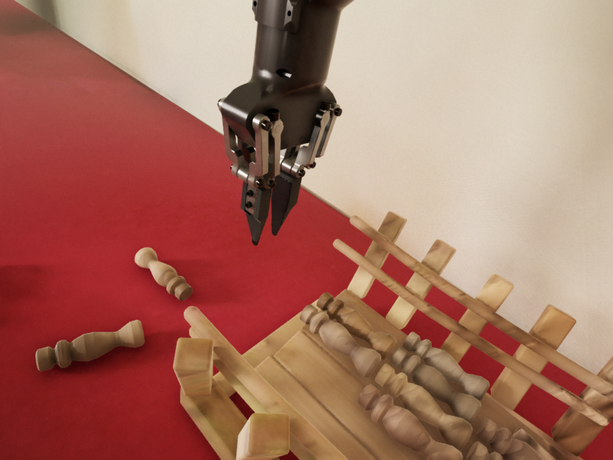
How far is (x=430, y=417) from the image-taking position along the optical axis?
0.261 metres

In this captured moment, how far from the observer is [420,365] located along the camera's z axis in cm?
29.3

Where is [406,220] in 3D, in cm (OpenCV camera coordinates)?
(9.9, -0.9, 35.4)

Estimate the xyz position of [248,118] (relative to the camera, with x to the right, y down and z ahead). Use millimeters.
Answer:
(-34, -66, 209)

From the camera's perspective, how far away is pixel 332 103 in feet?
0.870

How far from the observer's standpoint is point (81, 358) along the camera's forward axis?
28.7 cm

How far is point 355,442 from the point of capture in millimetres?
250

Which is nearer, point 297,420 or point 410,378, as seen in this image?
point 297,420

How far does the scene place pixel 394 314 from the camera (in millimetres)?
348

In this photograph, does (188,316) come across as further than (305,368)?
No

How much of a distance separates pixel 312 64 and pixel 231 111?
56mm

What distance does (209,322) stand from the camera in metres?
0.222

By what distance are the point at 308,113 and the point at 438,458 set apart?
0.817 ft

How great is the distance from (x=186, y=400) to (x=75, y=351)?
0.329ft

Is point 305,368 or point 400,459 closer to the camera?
point 400,459

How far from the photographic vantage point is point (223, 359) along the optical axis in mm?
208

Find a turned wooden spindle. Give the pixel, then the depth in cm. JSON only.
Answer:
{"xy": [146, 260], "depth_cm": 38.0}

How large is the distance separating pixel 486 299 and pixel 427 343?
6.4 centimetres
